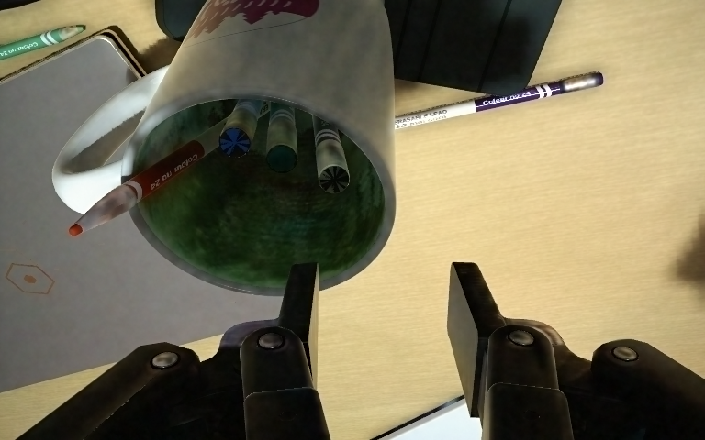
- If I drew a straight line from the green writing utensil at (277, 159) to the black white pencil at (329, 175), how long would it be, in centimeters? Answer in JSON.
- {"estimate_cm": 1.2}
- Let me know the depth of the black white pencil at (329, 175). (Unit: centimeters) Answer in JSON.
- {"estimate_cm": 15.1}
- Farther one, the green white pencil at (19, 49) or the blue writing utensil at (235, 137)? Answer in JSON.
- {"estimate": "green white pencil"}
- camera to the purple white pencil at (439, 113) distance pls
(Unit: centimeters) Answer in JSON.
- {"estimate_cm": 35.9}
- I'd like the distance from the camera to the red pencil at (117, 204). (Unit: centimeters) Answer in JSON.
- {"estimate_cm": 18.4}
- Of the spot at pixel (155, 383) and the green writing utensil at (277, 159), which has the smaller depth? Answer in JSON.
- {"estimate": "spot at pixel (155, 383)"}
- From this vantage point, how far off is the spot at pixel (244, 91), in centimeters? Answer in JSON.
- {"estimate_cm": 17.3}
